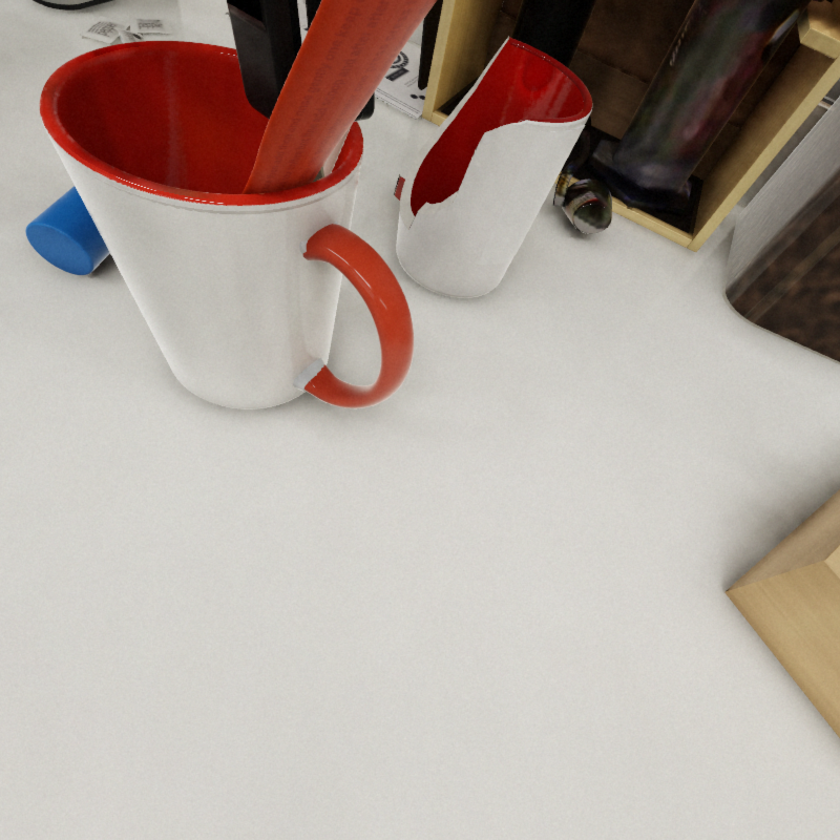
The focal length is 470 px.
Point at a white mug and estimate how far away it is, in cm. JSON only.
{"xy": [185, 267], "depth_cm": 14.2}
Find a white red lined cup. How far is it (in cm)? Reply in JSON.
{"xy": [484, 202], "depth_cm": 23.4}
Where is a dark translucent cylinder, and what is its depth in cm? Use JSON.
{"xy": [663, 148], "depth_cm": 37.6}
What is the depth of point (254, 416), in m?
0.220
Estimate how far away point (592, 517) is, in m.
0.235
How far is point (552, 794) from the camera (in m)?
0.169
